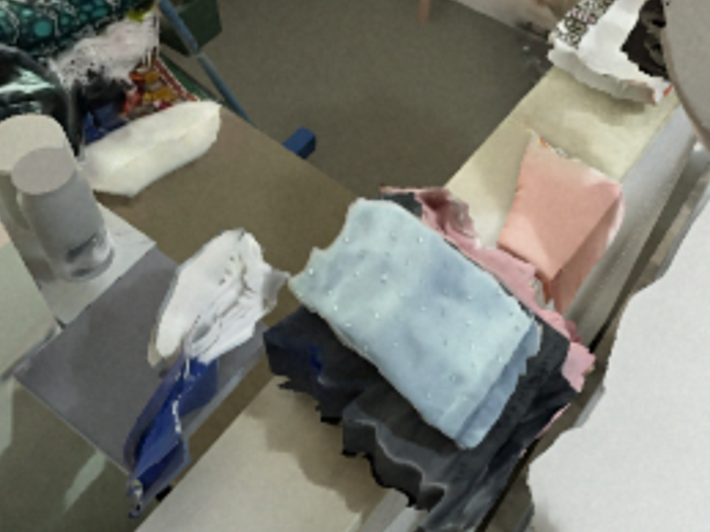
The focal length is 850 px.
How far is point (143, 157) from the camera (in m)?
1.502
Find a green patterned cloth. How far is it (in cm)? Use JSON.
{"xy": [50, 17], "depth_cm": 149.8}
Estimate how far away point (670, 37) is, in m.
0.787
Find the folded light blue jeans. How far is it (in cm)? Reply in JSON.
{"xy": [371, 303], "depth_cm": 67.8}
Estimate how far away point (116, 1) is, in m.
1.563
